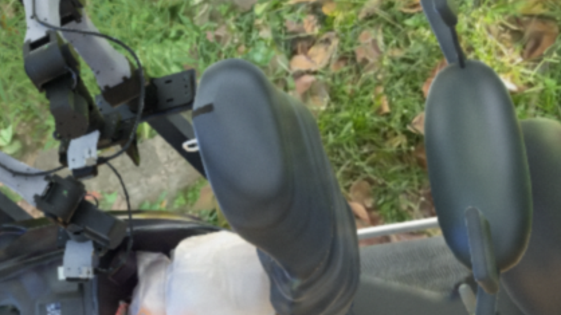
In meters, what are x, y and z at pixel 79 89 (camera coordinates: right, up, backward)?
(-0.343, 0.117, -3.993)

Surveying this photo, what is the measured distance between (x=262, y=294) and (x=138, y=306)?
260 millimetres

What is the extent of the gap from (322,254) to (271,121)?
11.10 inches

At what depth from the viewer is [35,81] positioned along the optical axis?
396.3 centimetres

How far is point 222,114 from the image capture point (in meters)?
3.761

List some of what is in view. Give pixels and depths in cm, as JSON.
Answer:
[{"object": "black scooter seat", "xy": [259, 149], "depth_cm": 377.8}, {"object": "black plastic panel", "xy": [39, 284], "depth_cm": 447.2}]

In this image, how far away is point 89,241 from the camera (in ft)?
14.232

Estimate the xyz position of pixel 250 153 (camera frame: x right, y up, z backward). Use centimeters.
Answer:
(-4.9, 0.6, -376.6)

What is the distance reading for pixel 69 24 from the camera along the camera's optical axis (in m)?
4.209

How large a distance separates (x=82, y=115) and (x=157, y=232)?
0.620m

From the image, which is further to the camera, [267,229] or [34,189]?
[34,189]

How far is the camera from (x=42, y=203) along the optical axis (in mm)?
4185

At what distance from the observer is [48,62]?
3947 millimetres

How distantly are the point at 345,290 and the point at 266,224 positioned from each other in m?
0.393

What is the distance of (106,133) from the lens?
158.80 inches

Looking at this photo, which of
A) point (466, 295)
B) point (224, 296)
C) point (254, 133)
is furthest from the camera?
point (224, 296)

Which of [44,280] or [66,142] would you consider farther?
[44,280]

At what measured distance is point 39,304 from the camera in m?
4.462
